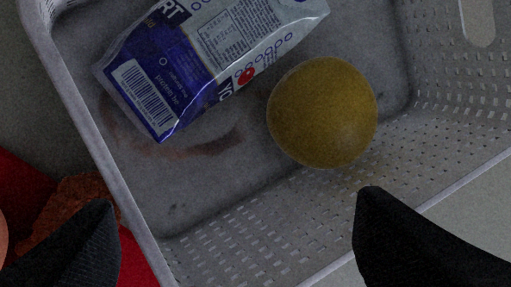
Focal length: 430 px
Prompt: Determine if the end effector, advanced 1.7 in along its pointing direction, would still be short of the spot at pixel [120, 280].
Response: yes

Prompt: How far is the yellow lemon from the end of the gripper fingers in inches?
Response: 4 in

Prompt: From the tips of the fingers, how far is it to the spot at pixel [158, 127] in inches?
Response: 3 in

Prompt: Estimate the left/right move needed to align the gripper with the spot at pixel [49, 183]. Give it in inches.
Response: left: 4 in

Prompt: Is the spot at pixel [49, 183] beyond where the jaws end up after a 5.5 in advance along their pointing direction?
Response: no

Prompt: In order to align with the spot at pixel [120, 280], should the arm translate left or right?
Response: left

Prompt: For the spot at pixel [120, 280], give the up-or-down offset from the gripper's boresight in the wrist image. Give it in inches.
Response: down: 4 in

